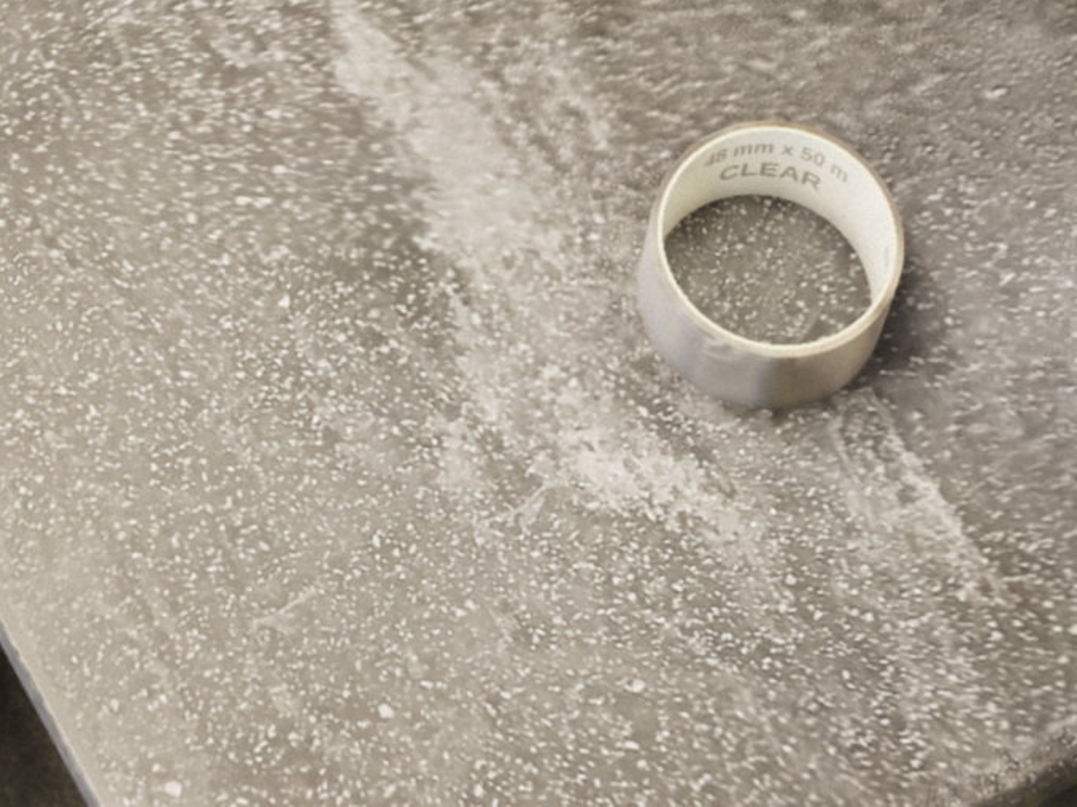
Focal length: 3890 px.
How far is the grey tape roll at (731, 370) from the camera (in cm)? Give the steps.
Real size ≈ 9.6 cm
Edge pixels: (735, 404), (805, 125)
Size in pixels = √((805 − 735)² + (404 − 125)²) = 288 px
Depth = focal length × real size ÷ size in pixels = 3890 × 9.6 ÷ 288 = 129.7 cm
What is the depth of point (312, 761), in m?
1.263
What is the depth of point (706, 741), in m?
1.269
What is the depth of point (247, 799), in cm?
125.8
